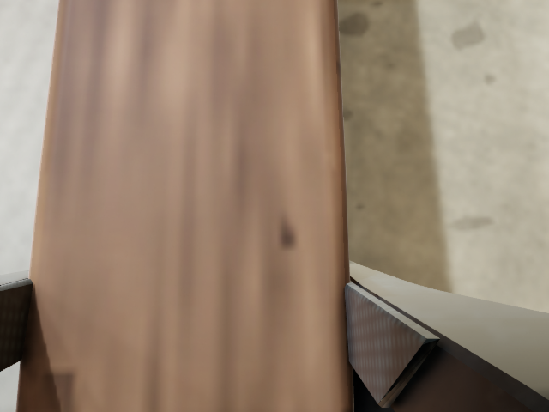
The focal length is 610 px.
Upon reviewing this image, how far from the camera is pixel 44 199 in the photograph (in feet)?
0.25

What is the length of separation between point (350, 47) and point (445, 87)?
1.02 inches

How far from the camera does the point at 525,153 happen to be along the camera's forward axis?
0.15 m

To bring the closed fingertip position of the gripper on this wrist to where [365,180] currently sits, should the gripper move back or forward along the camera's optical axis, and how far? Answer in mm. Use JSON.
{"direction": "forward", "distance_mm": 44}

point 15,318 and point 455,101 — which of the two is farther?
point 455,101

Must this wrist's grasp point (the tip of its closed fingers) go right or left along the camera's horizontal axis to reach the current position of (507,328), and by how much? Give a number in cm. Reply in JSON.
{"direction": "right", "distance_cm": 2.7}

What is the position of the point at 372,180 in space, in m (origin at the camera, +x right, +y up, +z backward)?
(0.023, 0.006, -0.146)

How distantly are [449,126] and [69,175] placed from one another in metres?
0.10

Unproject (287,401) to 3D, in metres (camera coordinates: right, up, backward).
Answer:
(0.001, -0.021, -0.067)

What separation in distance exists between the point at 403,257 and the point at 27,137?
9.3 centimetres

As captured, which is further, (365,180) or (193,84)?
(365,180)

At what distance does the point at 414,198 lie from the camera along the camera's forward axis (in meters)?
0.14

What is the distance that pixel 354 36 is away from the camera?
0.513 ft

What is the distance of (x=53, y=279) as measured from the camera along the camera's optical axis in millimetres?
72

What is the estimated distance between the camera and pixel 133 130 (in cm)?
7.8

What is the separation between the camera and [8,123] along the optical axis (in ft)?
0.49

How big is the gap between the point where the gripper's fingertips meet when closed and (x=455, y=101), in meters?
0.09

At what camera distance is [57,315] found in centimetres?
7.1

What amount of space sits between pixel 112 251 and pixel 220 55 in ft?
0.10

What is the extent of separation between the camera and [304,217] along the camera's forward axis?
74 mm

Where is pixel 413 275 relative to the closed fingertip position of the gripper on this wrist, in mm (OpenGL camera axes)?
(42, -1, -38)

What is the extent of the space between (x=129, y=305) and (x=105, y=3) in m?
0.04

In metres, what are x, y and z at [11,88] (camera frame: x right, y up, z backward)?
(-0.065, 0.029, -0.151)

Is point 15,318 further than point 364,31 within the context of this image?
No
